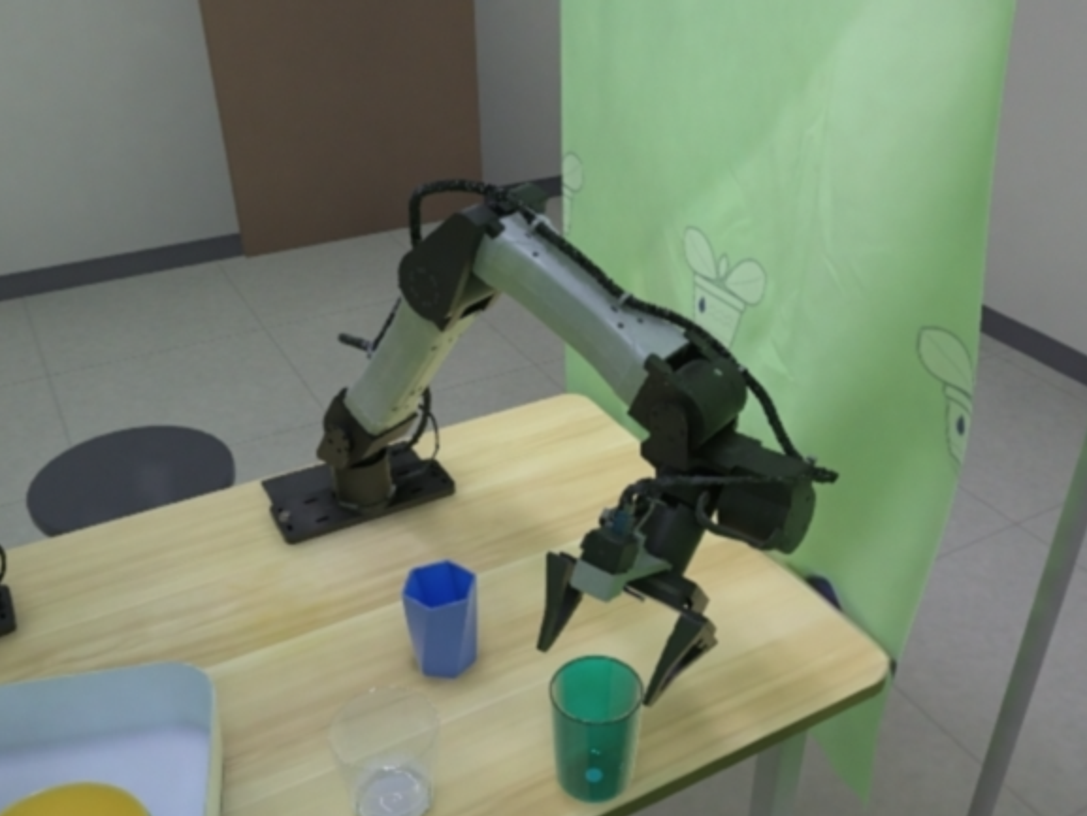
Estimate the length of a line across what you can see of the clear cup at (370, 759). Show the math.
True size ≈ 8.0 cm
Opposite edges: (332, 759), (438, 759)
Apparent size = 438 − 332 = 106 px
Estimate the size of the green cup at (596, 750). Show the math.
True size ≈ 11.6 cm
Opposite edges: (596, 655), (596, 802)
Apparent size = 802 − 655 = 147 px
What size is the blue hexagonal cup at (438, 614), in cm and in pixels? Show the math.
True size ≈ 10.5 cm
Opposite edges: (438, 561), (438, 676)
Apparent size = 676 − 561 = 115 px
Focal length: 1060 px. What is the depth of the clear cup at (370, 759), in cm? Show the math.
Distance = focal length × true size ÷ apparent size = 1060 × 8.0 ÷ 106 = 80.0 cm
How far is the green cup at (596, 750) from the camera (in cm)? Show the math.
Distance = focal length × true size ÷ apparent size = 1060 × 11.6 ÷ 147 = 83.6 cm
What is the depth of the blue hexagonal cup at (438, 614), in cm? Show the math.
Distance = focal length × true size ÷ apparent size = 1060 × 10.5 ÷ 115 = 96.8 cm
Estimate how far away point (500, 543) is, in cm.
114.8
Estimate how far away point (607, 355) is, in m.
0.837
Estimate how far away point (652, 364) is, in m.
0.806
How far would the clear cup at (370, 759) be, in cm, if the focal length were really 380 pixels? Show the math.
Distance = focal length × true size ÷ apparent size = 380 × 8.0 ÷ 106 = 28.7 cm
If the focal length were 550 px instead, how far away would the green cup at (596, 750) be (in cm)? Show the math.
Distance = focal length × true size ÷ apparent size = 550 × 11.6 ÷ 147 = 43.4 cm
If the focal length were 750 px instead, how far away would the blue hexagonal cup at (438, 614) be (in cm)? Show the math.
Distance = focal length × true size ÷ apparent size = 750 × 10.5 ÷ 115 = 68.5 cm
